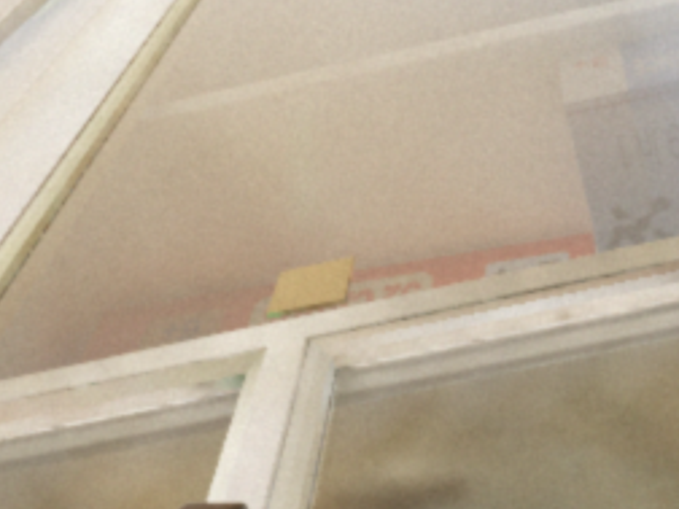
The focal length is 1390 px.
Question: I want the one farther from the camera, point (133, 399) or point (82, 17).
Answer: Point (82, 17).

Question: I want the one farther from the camera, point (346, 313) or point (154, 17).
Answer: Point (154, 17).

Question: I want the one farther from the camera, point (276, 335) or point (60, 84).
Answer: Point (60, 84).

Question: I'd like the distance from the camera to point (1, 52). Round it.
Answer: 82 centimeters.

Question: Could you tell me how far apart point (276, 335) and point (133, 399) really are? Round it.
Answer: 4 centimeters.

Question: Report the point-to-point distance between point (346, 313) and point (60, 84). Round it.
Answer: 35 centimeters.

